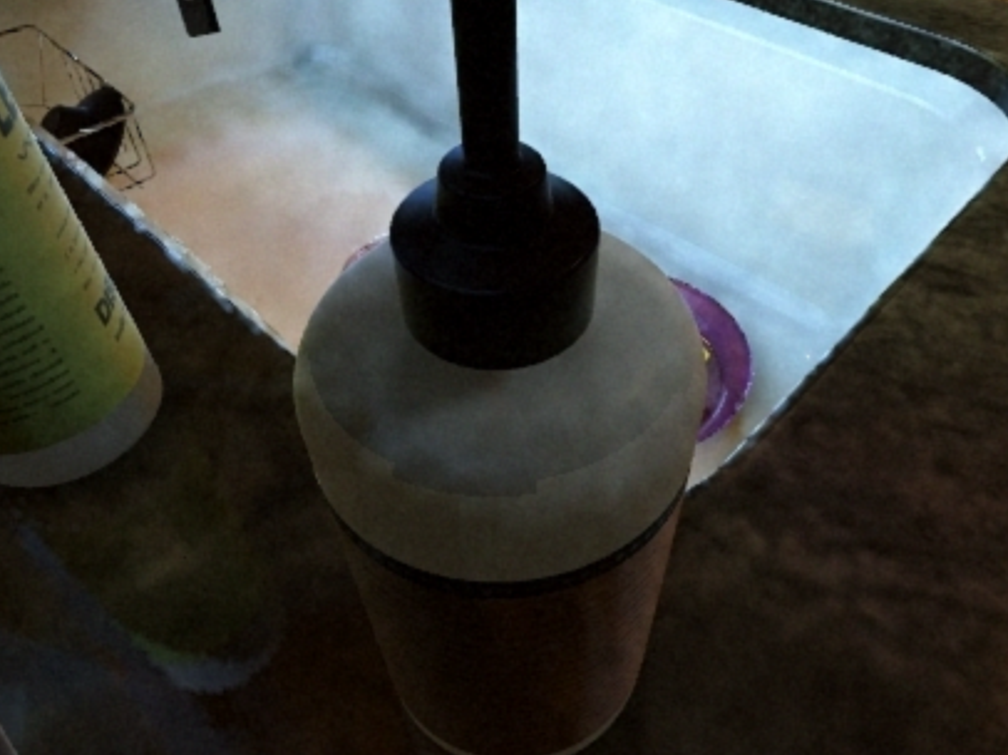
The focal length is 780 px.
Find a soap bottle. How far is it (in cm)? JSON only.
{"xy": [520, 520], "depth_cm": 10.3}
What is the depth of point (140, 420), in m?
0.252
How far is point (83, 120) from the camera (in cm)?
55.3
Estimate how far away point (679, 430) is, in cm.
11.2
